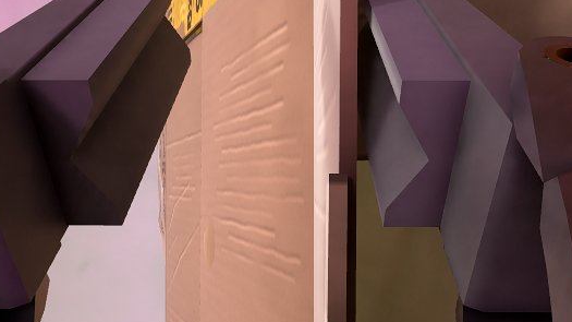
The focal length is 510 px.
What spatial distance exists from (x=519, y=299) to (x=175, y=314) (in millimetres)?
347

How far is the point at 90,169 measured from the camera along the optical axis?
0.065 meters

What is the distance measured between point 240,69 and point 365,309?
0.425 ft

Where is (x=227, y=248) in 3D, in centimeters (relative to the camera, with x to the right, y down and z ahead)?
(-3.1, 4.5, 26.6)

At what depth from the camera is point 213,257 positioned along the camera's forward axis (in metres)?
0.289

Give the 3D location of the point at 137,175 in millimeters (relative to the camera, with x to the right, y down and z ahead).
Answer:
(-22, 2, 75)

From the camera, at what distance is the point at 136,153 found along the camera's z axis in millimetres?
76

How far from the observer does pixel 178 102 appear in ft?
1.228

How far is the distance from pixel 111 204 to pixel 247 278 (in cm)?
17.6

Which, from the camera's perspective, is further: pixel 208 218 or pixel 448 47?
pixel 208 218

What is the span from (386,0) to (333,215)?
35mm

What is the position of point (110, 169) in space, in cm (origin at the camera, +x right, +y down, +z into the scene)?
(-2.4, 0.1, 6.9)

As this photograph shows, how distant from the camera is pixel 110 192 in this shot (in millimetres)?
67

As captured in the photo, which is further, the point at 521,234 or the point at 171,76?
the point at 171,76

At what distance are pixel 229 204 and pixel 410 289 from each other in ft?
0.392

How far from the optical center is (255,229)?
22.7 centimetres

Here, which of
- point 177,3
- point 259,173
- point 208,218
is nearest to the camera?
point 259,173

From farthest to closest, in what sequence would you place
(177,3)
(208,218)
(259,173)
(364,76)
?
(177,3)
(208,218)
(259,173)
(364,76)

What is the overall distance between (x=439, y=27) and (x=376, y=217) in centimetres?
13.4

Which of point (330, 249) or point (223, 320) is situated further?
point (223, 320)

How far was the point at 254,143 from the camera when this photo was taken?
0.756 feet

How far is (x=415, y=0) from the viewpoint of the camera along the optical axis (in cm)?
8.1

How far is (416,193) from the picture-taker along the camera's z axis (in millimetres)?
65
